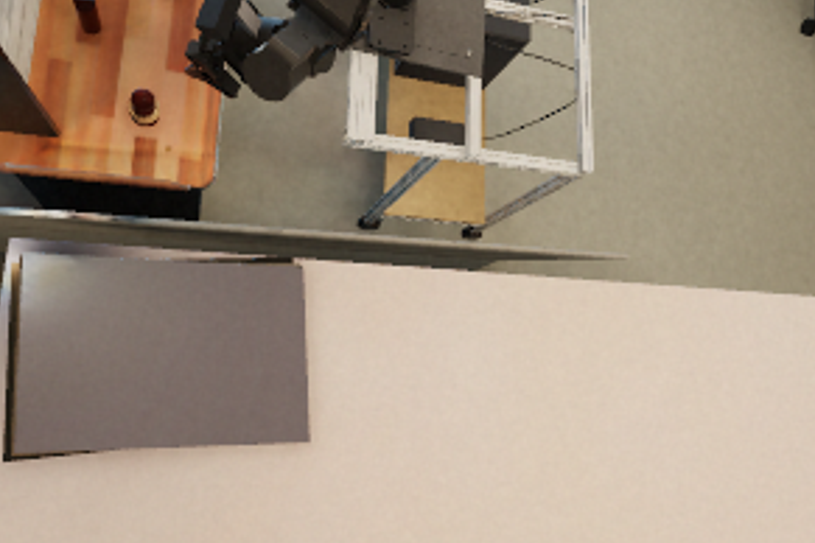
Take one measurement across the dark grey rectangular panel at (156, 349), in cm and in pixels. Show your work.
Actual span ≈ 20.9 cm
Edges: (156, 260), (156, 447)
Apparent span = 447 − 260 = 187 px
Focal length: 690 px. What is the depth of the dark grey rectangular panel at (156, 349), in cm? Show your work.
Distance from the camera = focal length × actual span ÷ apparent span = 690 × 20.9 ÷ 187 = 77.1 cm
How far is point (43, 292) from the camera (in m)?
0.749
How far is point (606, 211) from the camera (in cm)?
190.4
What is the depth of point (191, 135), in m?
1.013
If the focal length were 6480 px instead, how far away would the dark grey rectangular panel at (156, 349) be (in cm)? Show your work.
Distance from the camera = focal length × actual span ÷ apparent span = 6480 × 20.9 ÷ 187 = 724.2 cm
